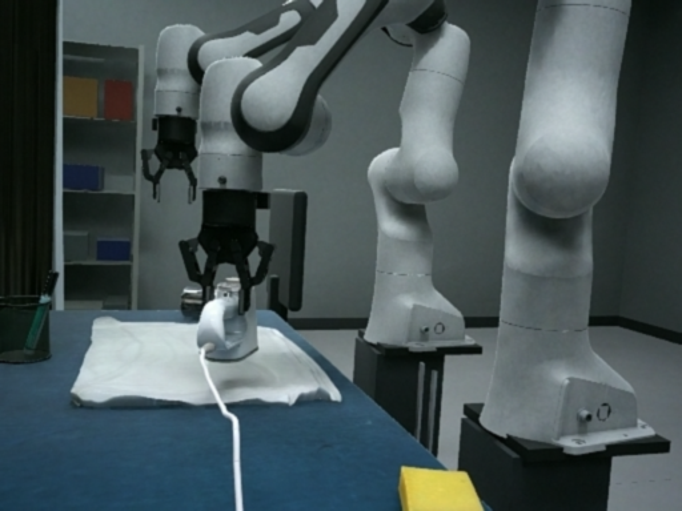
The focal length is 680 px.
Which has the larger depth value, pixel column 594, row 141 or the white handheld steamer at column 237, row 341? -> The white handheld steamer at column 237, row 341
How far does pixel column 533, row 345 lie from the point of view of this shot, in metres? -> About 0.837 metres
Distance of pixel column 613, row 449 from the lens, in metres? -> About 0.832 metres
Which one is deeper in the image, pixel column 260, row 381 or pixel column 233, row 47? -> Pixel column 233, row 47
